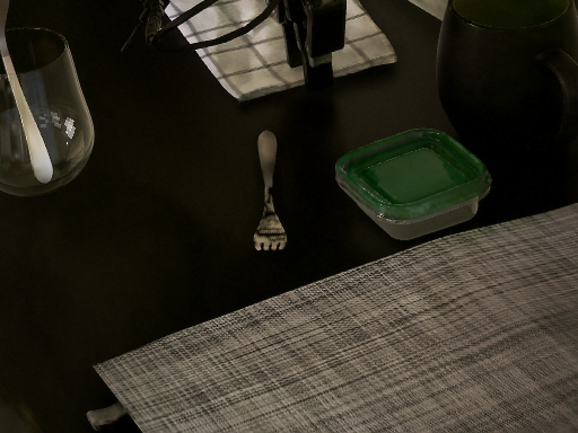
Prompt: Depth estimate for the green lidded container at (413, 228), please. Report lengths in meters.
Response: 1.30

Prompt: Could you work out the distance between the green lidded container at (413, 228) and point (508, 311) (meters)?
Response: 0.11

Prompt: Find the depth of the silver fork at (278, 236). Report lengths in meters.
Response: 1.32

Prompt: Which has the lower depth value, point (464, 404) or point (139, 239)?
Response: point (464, 404)

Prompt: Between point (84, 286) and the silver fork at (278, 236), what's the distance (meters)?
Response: 0.14

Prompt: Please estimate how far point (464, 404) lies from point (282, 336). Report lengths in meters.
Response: 0.13

